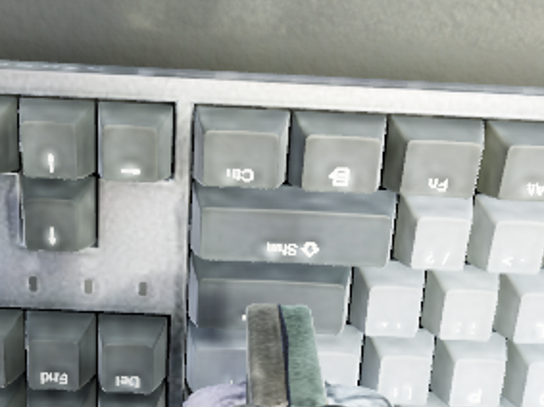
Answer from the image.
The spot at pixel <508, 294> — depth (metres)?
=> 0.216
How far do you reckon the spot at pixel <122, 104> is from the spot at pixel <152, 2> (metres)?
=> 0.029
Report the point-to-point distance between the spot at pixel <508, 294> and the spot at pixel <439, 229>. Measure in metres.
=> 0.029
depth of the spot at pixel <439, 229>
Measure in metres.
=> 0.205
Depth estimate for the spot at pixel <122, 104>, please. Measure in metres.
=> 0.200
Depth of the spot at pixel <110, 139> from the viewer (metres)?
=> 0.193
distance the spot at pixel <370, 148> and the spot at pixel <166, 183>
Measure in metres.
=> 0.051
